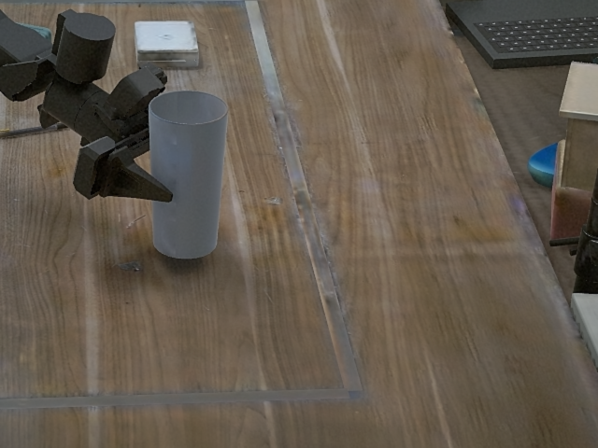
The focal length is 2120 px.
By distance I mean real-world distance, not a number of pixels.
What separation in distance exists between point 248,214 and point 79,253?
0.705 ft

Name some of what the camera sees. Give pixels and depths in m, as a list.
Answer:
- small white box (170,37): 2.848 m
- tall bluish cup (181,221): 2.306 m

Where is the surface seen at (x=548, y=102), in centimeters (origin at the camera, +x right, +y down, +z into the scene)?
(35.1, -17.2, 298.5)

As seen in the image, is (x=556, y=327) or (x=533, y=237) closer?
(x=556, y=327)

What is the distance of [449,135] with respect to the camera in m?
2.674

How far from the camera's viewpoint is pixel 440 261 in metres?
2.384

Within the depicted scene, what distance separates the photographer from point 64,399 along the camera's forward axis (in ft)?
6.898

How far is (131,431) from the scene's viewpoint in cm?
205.9

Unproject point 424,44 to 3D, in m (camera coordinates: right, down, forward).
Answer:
(0.174, -0.249, 2.928)

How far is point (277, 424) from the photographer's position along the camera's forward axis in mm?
2081

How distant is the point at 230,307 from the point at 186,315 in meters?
0.050

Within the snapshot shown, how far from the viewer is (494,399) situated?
2.138 metres

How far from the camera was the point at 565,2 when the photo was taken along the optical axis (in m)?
3.273

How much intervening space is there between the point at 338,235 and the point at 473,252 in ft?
0.509

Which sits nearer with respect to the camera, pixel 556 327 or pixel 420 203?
pixel 556 327

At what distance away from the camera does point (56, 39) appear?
2353 millimetres

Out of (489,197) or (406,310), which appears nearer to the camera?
(406,310)

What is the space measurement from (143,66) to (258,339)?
1.129 ft
